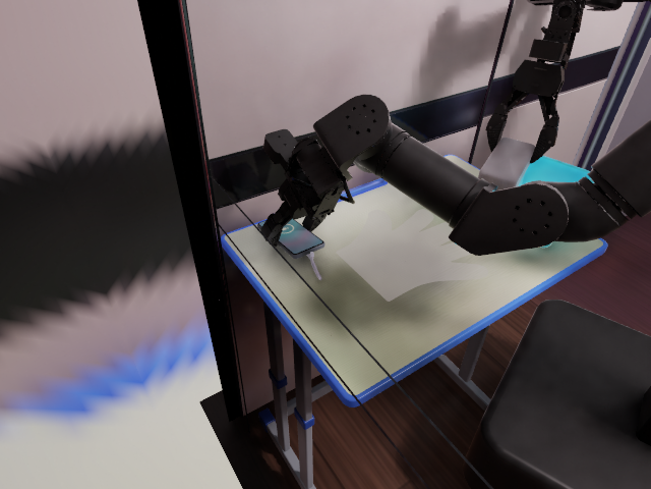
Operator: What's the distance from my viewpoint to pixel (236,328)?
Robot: 1.168 metres
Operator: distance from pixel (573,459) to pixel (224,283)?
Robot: 0.851 metres
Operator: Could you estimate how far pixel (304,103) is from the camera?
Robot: 0.897 metres
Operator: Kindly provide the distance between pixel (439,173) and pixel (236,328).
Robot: 0.725 metres
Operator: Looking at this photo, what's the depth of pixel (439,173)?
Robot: 0.633 metres
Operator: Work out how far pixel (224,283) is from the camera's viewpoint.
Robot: 1.008 metres
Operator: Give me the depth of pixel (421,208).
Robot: 1.042 metres
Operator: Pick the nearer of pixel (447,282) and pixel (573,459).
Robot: pixel (447,282)
